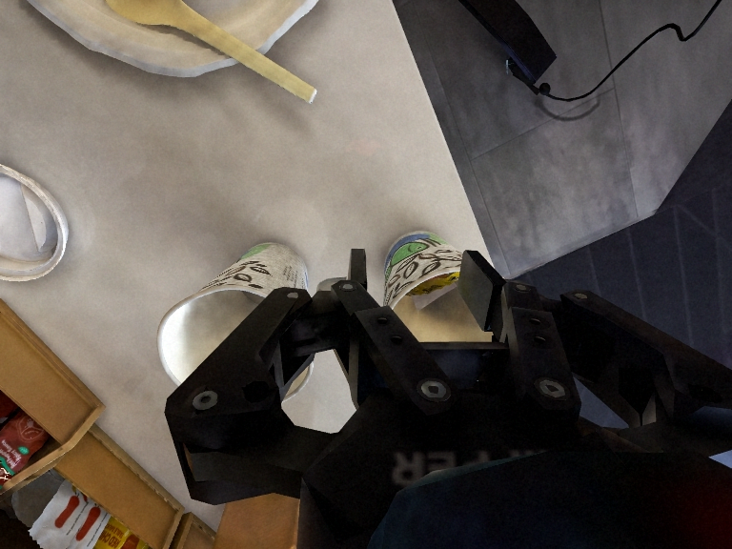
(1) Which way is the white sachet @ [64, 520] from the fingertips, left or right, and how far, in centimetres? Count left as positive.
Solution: 29
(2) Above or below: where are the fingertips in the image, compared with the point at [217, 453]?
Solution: above
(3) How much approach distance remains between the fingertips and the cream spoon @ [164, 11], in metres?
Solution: 0.12
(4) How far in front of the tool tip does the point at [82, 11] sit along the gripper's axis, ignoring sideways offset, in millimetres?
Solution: 109
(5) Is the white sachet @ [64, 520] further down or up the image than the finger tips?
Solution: down
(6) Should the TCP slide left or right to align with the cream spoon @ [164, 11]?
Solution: left
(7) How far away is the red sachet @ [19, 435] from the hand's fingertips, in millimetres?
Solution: 356
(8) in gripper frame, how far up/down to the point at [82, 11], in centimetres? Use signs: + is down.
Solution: -12
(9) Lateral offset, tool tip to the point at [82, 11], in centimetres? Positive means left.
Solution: 19
